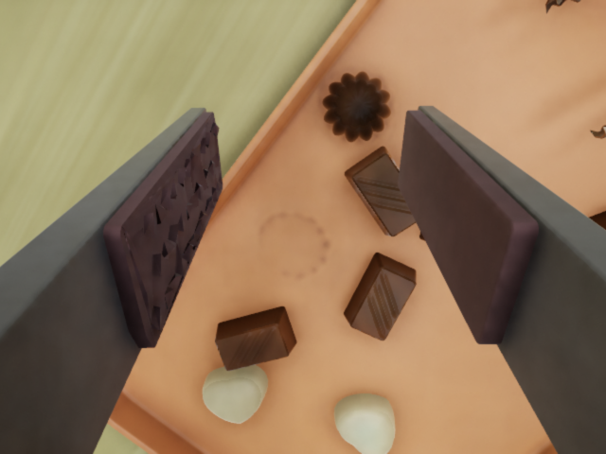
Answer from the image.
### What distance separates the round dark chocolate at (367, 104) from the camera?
Maybe 157 mm.

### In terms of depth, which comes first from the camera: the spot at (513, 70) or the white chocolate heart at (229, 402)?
The spot at (513, 70), it seems.

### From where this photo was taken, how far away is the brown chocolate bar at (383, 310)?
180 mm from the camera.

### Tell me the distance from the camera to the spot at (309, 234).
Its depth is about 190 mm.

